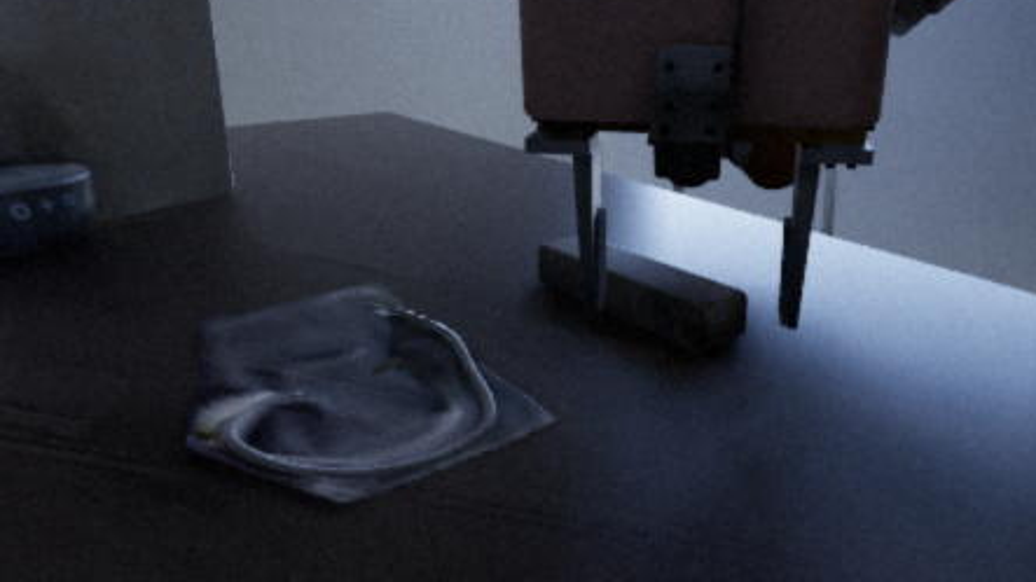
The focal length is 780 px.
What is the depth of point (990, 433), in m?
0.320
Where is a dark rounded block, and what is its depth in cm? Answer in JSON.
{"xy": [679, 302], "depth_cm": 39.4}
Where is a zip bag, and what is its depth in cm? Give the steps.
Location: (384, 428)
Endpoints: (187, 431), (485, 366)
Size in the image = sqrt((485 - 187)**2 + (431 - 366)**2) = 305 px
True size ~ 12.8 cm
Depth = focal length * true size / size in the image = 780 * 12.8 / 305 = 32.7 cm
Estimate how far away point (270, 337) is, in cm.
41.0
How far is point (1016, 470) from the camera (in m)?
0.295
